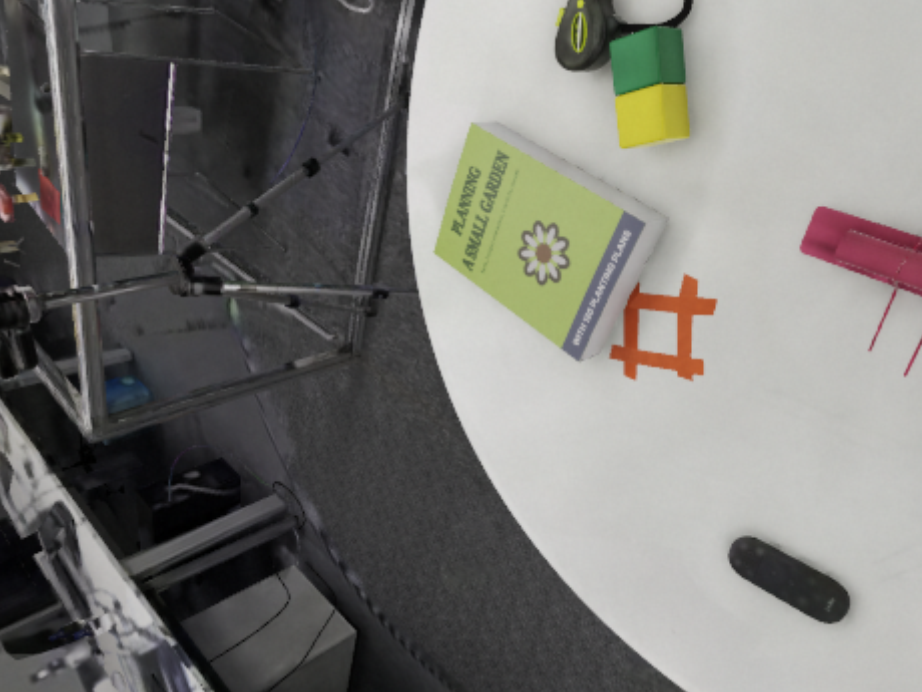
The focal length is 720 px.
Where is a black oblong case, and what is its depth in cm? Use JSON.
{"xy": [812, 586], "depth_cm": 72.2}
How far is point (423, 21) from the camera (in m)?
0.912
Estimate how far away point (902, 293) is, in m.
0.608
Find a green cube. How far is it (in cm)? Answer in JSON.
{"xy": [654, 47], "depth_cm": 65.8}
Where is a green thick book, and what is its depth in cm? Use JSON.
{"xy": [550, 229], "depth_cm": 80.0}
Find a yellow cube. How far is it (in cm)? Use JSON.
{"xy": [656, 103], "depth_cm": 67.0}
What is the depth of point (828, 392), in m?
0.672
